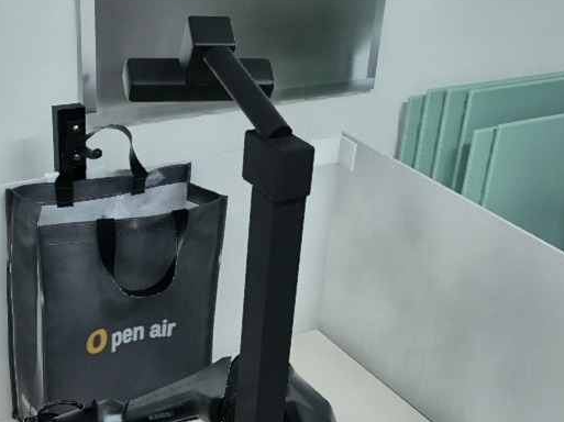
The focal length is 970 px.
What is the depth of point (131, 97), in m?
0.777
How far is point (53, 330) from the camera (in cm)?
136.1
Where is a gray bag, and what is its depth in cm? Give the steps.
Position in the image: (80, 300)
Edges: (6, 277), (218, 274)
Size in the image = √((218 - 6)² + (277 - 274)²) = 212 px
Physical size ≈ 31.3 cm
Distance = focal length · physical size / size in the image = 970 · 31.3 / 212 = 143.2 cm
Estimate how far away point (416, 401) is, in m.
1.700
